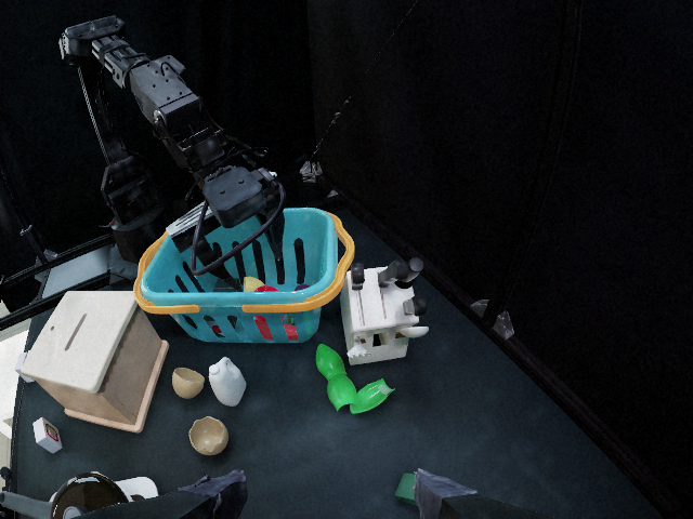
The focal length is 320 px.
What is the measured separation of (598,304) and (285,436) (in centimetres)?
37.5

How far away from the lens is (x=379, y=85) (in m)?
0.487

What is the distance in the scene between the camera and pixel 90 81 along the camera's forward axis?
0.373 meters

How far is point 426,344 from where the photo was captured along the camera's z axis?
42.2cm

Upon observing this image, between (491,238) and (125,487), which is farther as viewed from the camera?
(491,238)

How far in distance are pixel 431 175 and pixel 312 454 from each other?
0.405 meters

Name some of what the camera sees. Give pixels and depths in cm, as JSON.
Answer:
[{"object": "toy kitchen knife", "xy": [392, 275], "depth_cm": 29.3}, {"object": "green toy husk leaf", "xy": [330, 362], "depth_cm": 39.2}, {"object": "beige broken eggshell", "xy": [183, 382], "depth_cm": 33.3}, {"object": "teal basket", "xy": [324, 237], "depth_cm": 44.8}, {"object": "wooden box", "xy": [74, 362], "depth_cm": 26.1}]

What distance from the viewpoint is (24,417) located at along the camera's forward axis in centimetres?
28.0

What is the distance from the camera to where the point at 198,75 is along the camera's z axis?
0.575m

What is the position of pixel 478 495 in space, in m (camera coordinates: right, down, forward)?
(0.039, 0.071, 0.074)

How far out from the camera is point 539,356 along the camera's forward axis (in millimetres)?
377

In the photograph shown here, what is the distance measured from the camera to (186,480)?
0.271 metres

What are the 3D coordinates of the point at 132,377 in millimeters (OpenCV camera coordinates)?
(-265, 147, 323)

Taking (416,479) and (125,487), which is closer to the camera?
(416,479)

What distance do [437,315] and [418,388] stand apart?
12.8 centimetres

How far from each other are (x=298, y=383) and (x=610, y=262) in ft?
1.247

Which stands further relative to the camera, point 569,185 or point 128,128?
point 128,128

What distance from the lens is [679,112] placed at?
5.53 inches
